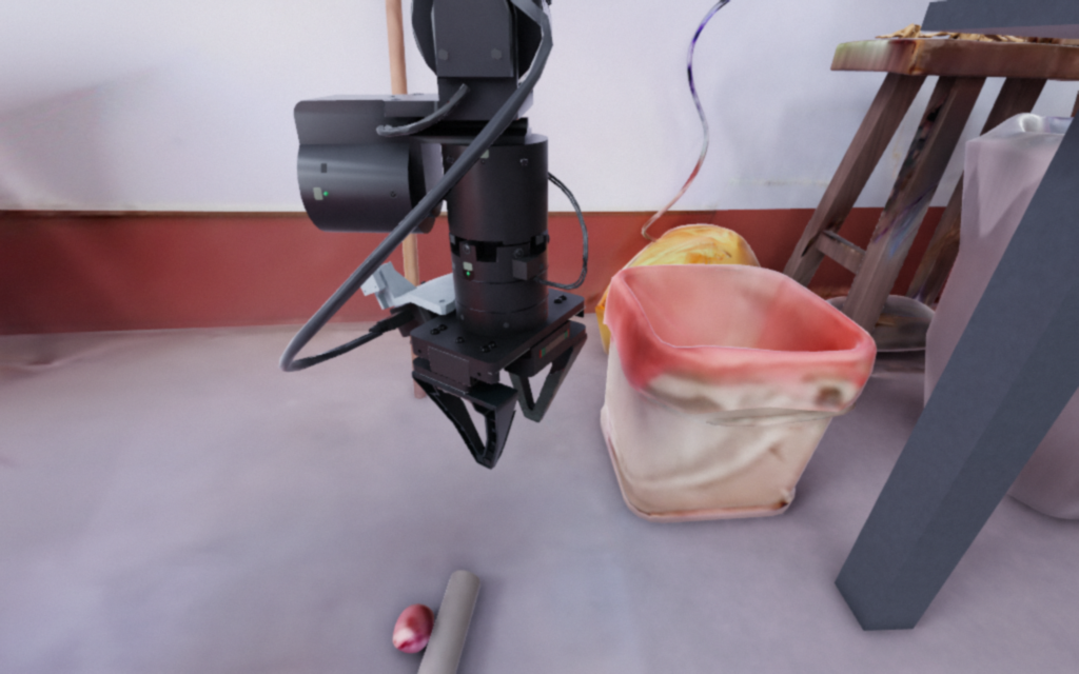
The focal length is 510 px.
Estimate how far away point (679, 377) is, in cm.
40.6
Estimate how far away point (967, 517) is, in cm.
34.5
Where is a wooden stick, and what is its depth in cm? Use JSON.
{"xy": [398, 31], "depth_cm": 57.0}
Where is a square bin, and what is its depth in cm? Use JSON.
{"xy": [762, 343], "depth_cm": 57.8}
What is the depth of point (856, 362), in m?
0.412
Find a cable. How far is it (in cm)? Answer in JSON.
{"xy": [665, 209], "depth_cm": 73.8}
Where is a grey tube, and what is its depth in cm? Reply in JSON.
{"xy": [453, 620], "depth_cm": 37.7}
